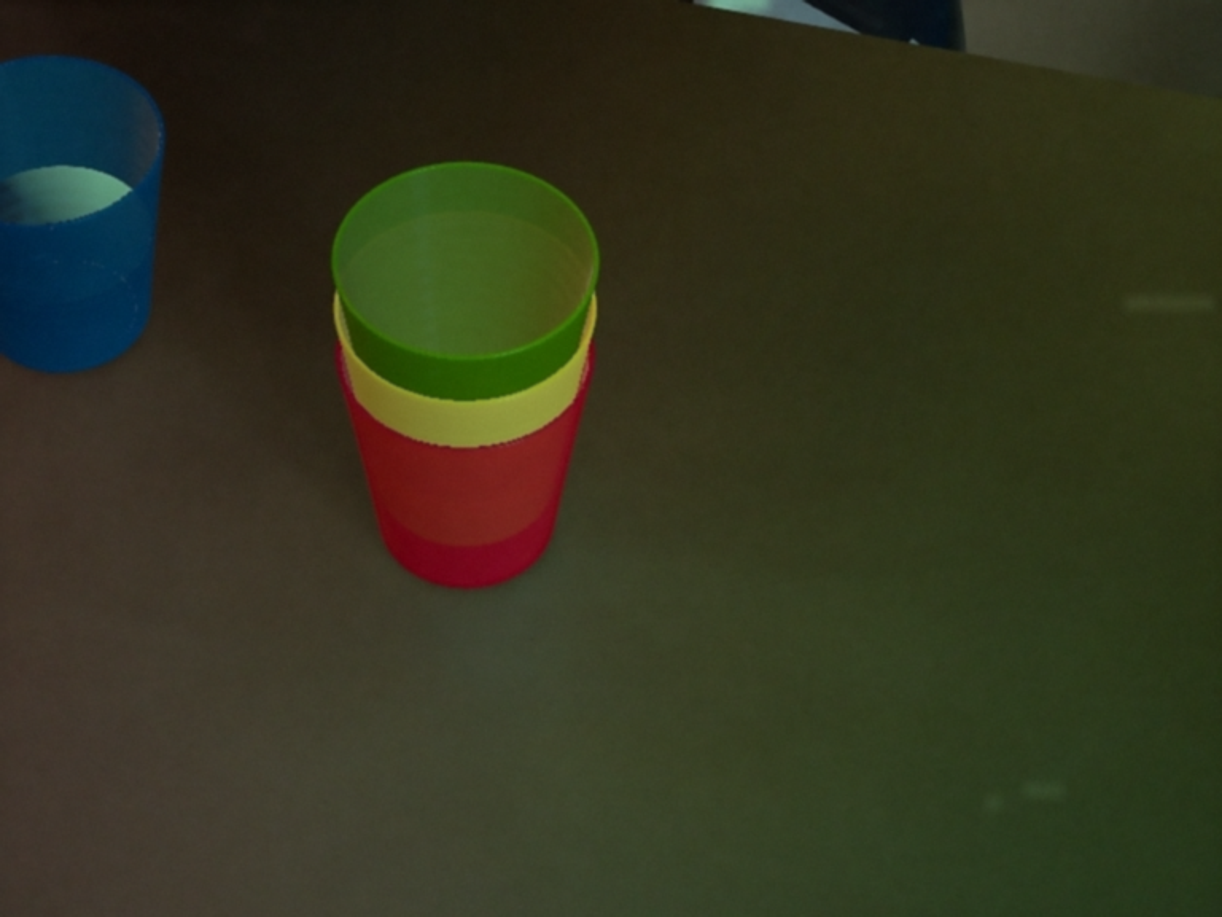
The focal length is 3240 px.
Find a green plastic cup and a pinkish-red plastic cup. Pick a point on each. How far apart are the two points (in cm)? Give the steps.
Green plastic cup: at (478, 236), depth ≈ 98.2 cm
Pinkish-red plastic cup: at (511, 489), depth ≈ 97.3 cm
Difference in the image plane ≈ 7.7 cm
Depth difference = 98.2 − 97.3 = 0.9 cm
Total distance = √(difference in the image plane² + depth difference²) = √(7.7² + 0.9²) = 7.8 cm
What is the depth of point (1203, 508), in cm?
105.0
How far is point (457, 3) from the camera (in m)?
1.195
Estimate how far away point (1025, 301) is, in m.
1.107
